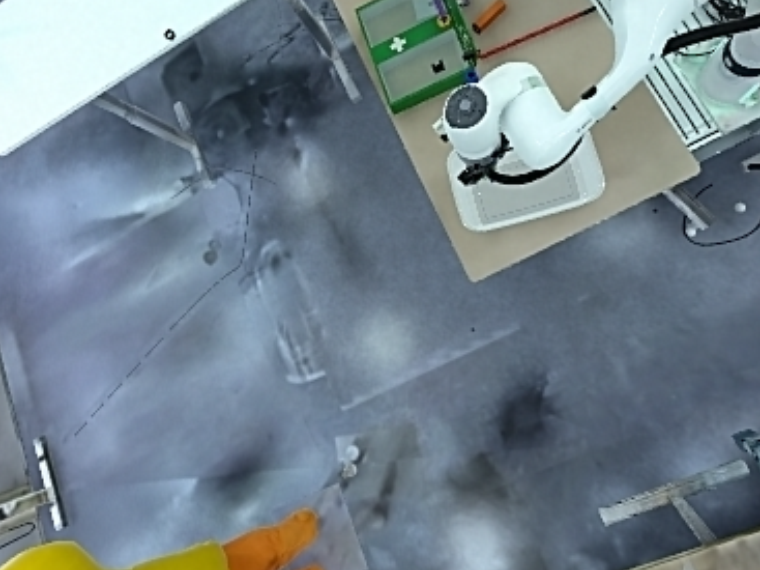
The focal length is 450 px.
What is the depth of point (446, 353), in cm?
200.9
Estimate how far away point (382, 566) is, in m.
1.969
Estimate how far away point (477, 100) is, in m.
0.689
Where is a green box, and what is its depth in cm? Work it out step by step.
Position in the image: (396, 38)
Opposite edges: (368, 51), (461, 14)
Size in the image = sqrt((461 - 368)^2 + (51 - 14)^2) = 100 px
True size ≈ 26.9 cm
Depth = focal length * true size / size in the image = 450 * 26.9 / 100 = 121.0 cm
